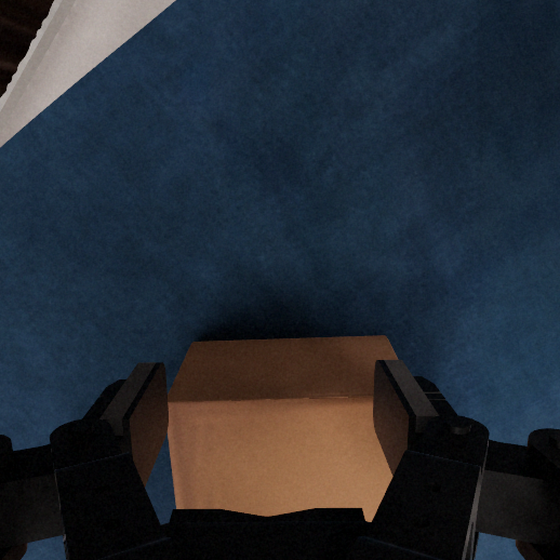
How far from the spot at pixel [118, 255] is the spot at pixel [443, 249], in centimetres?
14.0 centimetres
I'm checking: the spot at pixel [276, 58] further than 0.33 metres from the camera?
no
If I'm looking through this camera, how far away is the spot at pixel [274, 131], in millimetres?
217 millimetres
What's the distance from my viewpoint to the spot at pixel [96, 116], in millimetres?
216 millimetres
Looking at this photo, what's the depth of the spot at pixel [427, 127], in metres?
0.216 metres
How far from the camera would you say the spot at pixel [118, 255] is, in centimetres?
23.0 centimetres
